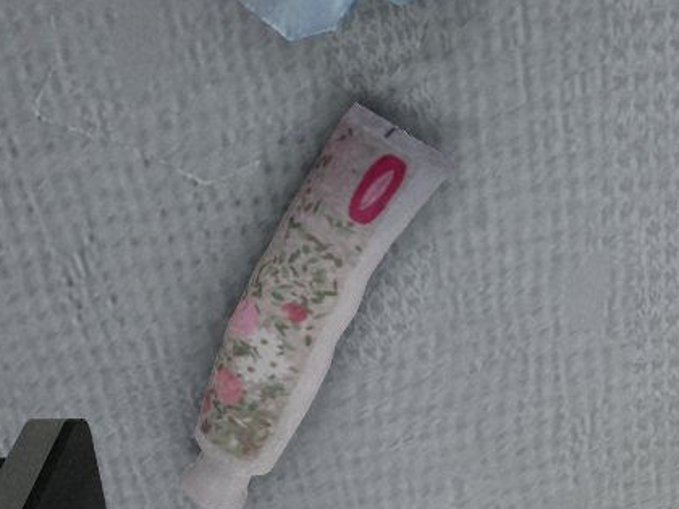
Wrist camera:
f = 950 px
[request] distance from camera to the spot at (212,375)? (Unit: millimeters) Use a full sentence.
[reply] Looking through the camera, the spot at (212,375) is about 399 mm away.
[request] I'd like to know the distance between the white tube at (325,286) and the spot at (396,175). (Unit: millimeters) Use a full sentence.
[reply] Between the white tube at (325,286) and the spot at (396,175), the distance is 54 mm.
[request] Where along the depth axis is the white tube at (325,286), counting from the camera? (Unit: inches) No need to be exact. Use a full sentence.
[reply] In camera coordinates, the white tube at (325,286) has a depth of 15 in.
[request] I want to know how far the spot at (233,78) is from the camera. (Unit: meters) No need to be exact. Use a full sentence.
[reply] The spot at (233,78) is at a depth of 0.37 m.
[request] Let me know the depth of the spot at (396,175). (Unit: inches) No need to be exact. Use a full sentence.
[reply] The distance between the lens and the spot at (396,175) is 14 in.
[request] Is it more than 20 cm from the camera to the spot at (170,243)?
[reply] Yes.
